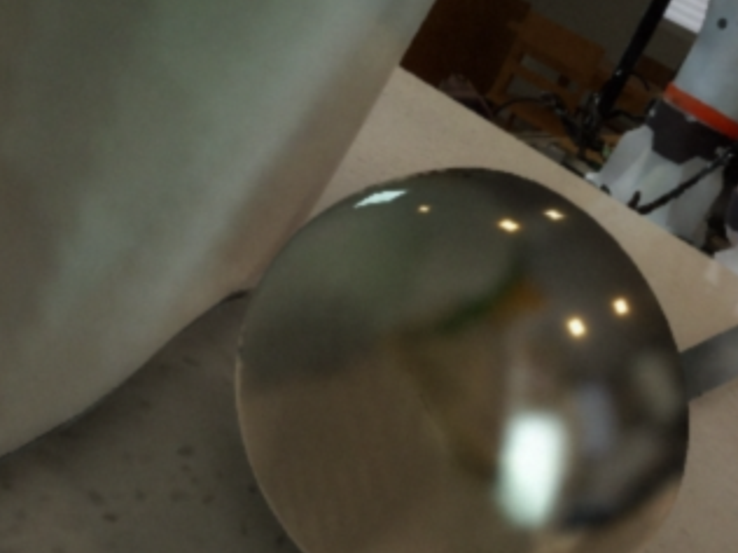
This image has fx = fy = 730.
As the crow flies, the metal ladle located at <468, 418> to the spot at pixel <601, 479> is 17mm.
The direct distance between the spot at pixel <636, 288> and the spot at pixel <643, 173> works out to 923mm.
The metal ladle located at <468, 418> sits 77mm from the camera.
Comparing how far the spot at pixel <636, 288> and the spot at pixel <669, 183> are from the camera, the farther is the spot at pixel <669, 183>.
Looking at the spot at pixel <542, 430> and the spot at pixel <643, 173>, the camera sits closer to the spot at pixel <542, 430>.
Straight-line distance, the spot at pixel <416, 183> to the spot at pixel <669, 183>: 919mm.
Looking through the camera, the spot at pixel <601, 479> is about 79mm away.
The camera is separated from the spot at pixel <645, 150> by 942mm.
